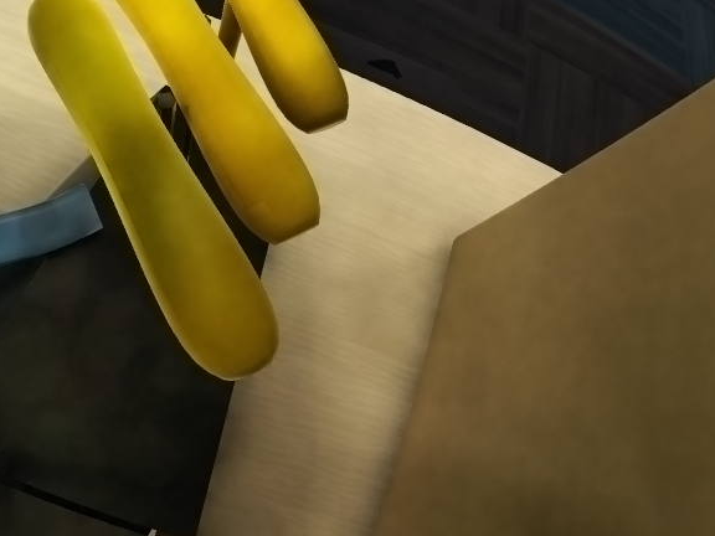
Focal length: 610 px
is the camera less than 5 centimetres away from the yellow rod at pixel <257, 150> No
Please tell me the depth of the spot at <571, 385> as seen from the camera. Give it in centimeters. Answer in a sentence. Along the camera's viewing axis, the spot at <571, 385> is 13.6 centimetres out.
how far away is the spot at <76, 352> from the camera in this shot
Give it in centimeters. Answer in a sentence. The spot at <76, 352> appears at a camera distance of 14.6 centimetres.
